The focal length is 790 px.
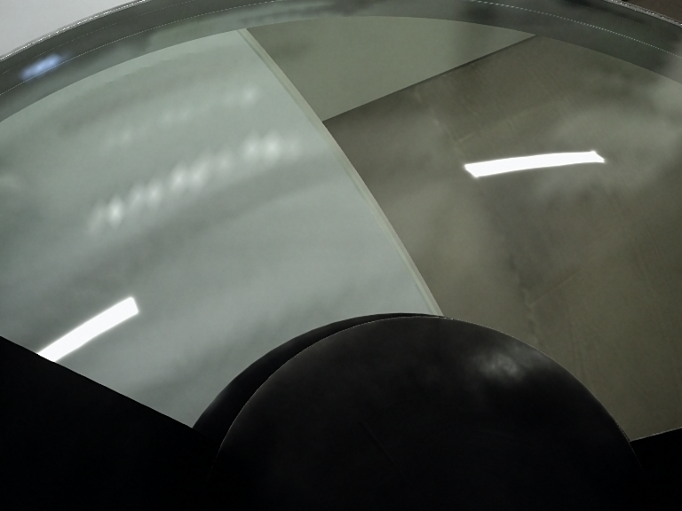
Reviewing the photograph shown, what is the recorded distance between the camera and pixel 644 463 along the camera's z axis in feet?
0.25

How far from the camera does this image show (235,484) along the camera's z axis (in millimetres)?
74

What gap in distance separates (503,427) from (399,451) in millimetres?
10

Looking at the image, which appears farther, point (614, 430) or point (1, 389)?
point (614, 430)

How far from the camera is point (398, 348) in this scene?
7.9 cm

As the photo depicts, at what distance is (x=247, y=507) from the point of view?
7.2cm

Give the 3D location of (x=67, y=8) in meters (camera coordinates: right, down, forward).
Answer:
(-0.075, -0.068, 0.218)

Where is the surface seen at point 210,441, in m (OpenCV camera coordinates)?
(-0.013, 0.019, 0.079)

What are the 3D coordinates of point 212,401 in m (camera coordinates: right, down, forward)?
(-0.016, 0.018, 0.100)

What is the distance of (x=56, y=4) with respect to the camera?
21.9cm

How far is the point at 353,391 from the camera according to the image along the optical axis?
0.08m

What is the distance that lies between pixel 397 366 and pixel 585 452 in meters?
0.02

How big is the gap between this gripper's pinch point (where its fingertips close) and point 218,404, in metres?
0.03

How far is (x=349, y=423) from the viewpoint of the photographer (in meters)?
0.07

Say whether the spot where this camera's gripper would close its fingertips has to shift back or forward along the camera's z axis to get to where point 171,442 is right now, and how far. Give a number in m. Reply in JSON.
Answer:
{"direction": "back", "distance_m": 0.026}

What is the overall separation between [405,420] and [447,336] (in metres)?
0.01

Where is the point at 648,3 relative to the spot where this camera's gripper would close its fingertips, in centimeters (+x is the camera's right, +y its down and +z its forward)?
(47.5, -42.1, 115.7)

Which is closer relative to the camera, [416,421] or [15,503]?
[15,503]

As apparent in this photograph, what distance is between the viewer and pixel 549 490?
7.1 cm

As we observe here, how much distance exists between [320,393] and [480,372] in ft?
0.05

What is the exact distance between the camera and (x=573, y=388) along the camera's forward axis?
0.08 meters

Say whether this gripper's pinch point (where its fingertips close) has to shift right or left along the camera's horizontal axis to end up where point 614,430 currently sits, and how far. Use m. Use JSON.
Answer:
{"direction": "right", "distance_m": 0.019}
